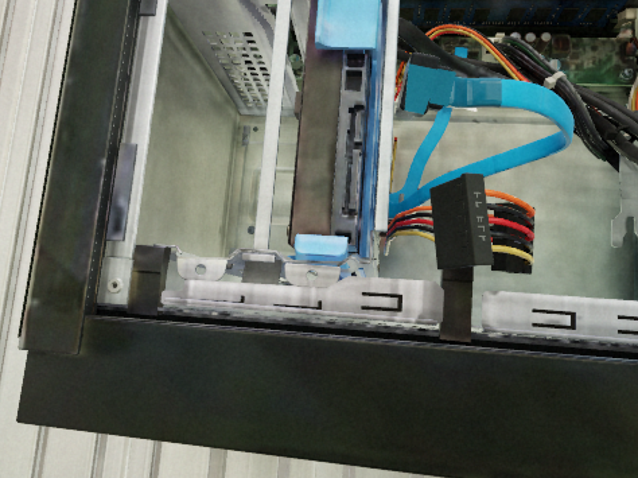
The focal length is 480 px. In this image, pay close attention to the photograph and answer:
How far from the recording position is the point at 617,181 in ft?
0.964

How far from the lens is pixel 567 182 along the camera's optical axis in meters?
0.297

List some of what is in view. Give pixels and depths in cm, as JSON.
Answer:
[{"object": "fitted memory module", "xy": [537, 12], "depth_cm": 28.1}, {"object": "black power connector", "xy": [451, 199], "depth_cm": 13.2}, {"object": "blue data cable", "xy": [421, 78], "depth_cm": 11.2}]

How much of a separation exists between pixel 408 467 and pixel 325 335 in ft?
0.131

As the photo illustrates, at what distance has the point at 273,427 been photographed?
131mm

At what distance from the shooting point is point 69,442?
312 millimetres

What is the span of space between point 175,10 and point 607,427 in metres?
0.225

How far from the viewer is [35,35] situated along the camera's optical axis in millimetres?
363

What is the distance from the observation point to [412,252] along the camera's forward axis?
0.302 metres

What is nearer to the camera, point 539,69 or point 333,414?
point 333,414

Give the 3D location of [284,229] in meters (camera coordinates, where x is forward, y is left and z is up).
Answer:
(0.312, 0.022, 0.006)

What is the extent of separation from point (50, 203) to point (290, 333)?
0.083 meters

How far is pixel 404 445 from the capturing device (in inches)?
4.97

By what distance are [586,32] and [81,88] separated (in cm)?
28.8

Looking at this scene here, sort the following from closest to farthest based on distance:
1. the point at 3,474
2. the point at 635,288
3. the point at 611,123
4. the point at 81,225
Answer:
the point at 81,225 < the point at 611,123 < the point at 635,288 < the point at 3,474

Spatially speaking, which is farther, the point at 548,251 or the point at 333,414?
the point at 548,251

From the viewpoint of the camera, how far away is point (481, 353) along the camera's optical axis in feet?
0.418

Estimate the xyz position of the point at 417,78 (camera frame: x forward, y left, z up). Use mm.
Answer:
(112, -23, 38)
